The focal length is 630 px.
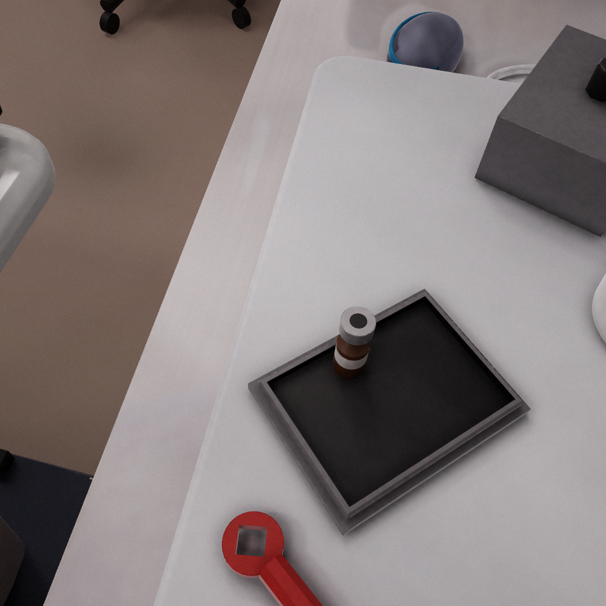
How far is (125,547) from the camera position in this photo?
12.85 inches

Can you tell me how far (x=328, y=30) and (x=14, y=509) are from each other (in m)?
0.77

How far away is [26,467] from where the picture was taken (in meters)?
0.94

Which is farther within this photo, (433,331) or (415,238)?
(415,238)

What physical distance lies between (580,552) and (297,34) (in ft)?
1.59

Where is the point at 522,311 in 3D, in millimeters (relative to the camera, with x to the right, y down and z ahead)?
(122, 5, 349)

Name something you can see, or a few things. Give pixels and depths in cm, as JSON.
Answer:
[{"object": "shallow black container", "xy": [350, 447], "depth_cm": 29.3}, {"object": "brown vial", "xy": [346, 353], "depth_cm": 29.3}]

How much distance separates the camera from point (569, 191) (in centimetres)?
37.1

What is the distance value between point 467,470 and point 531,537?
0.04 meters

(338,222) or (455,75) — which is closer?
(338,222)

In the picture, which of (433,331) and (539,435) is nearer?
(539,435)

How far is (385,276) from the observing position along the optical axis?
358mm

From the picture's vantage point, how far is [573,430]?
311 mm

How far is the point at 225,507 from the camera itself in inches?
11.14

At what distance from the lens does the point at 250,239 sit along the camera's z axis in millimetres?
443

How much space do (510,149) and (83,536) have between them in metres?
0.32

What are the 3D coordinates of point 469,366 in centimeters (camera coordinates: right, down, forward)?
(8.5, 3.2, 32.0)

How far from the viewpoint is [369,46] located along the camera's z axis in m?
0.57
